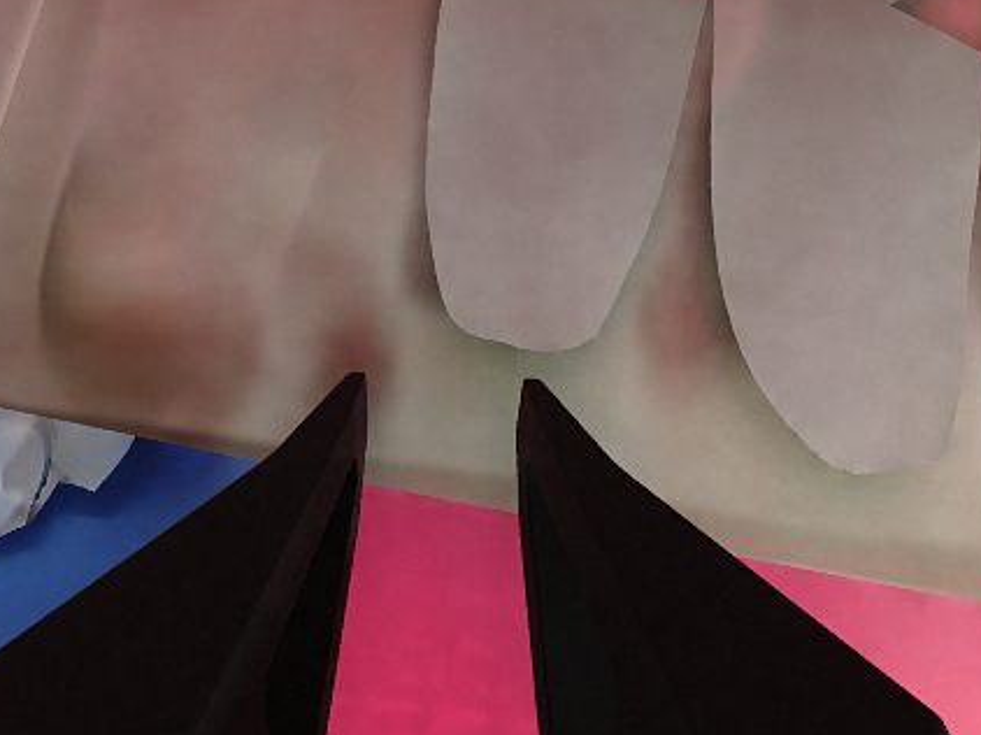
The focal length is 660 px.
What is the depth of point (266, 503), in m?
0.07
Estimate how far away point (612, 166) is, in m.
0.15
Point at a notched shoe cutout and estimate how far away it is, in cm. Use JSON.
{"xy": [526, 201], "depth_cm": 14.8}
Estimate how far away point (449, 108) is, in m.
0.15
